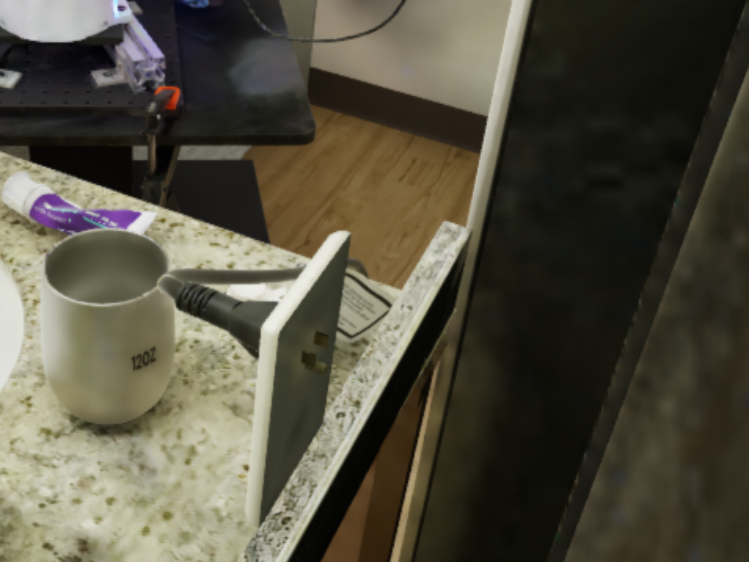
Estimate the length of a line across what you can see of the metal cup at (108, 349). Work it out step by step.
True span ≈ 12.6 cm
Edges: (108, 228), (108, 423)
Span in pixels = 423 − 228 = 195 px
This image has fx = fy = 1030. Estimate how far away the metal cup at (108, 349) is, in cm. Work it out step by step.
Depth = focal length × true span / span in pixels = 1030 × 12.6 / 195 = 66.6 cm
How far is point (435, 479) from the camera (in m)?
0.95
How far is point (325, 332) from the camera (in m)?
0.44
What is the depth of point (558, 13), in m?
0.66
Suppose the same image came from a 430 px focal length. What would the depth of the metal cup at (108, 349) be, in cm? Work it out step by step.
Depth = focal length × true span / span in pixels = 430 × 12.6 / 195 = 27.8 cm
